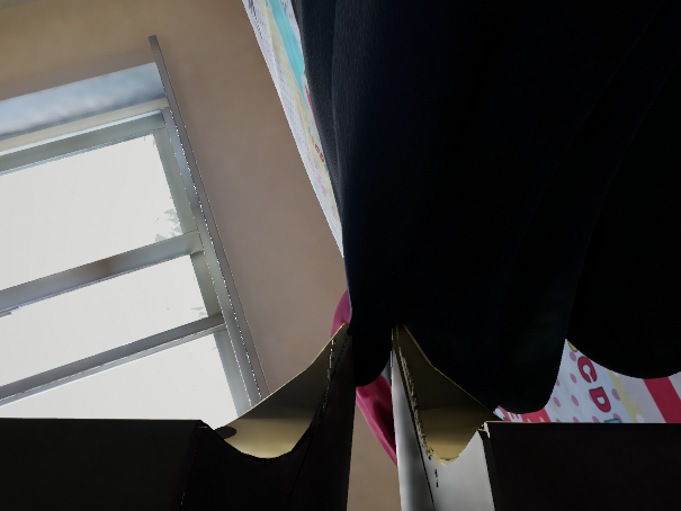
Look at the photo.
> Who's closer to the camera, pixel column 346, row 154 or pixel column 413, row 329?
Pixel column 346, row 154.
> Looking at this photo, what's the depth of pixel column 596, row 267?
19.6cm.
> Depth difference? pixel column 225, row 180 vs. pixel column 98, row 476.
149.8cm.
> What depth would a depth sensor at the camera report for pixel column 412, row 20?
8.8cm.
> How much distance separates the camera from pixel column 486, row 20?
8.1cm.
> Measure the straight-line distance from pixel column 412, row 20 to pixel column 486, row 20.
1.3cm.
